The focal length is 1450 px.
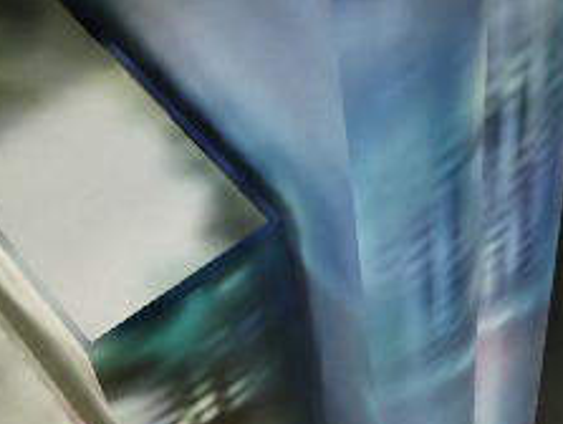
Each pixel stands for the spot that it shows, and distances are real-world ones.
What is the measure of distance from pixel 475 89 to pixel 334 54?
3.0 centimetres

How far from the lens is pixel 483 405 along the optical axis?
0.289 meters

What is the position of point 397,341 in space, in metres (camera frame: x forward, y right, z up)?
(0.218, 0.017, -0.019)

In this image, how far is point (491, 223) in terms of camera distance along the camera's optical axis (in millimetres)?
227

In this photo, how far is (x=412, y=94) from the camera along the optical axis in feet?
0.547

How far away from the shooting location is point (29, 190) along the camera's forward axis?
0.204m

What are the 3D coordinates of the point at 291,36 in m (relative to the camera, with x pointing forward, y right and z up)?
(0.161, 0.001, 0.020)

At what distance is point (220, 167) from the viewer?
203 millimetres

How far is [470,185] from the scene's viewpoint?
0.196m

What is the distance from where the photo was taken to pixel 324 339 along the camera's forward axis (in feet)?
0.774

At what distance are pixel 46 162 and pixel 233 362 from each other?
0.131ft

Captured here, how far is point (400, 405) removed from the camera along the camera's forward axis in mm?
238

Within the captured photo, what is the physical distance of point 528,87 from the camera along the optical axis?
202mm

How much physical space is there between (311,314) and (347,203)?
2.12 inches

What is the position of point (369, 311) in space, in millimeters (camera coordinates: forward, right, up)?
(206, 13, -14)
